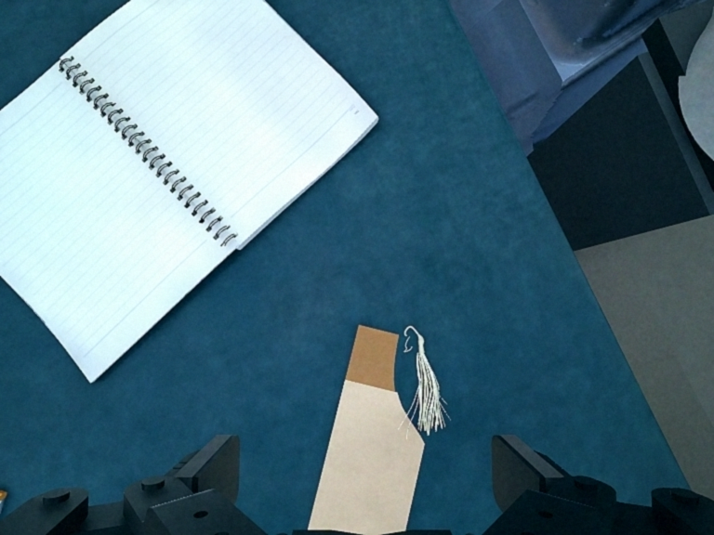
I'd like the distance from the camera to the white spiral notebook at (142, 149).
About 32.2 cm from the camera.
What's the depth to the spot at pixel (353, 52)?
Estimated at 33.7 cm.
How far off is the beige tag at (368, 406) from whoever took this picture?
Somewhere near 31.0 cm.
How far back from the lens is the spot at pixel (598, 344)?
The depth is 31.2 cm.
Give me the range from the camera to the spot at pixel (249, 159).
Roughly 31.8 cm.
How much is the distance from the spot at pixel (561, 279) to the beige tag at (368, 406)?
Roughly 17.5 cm.
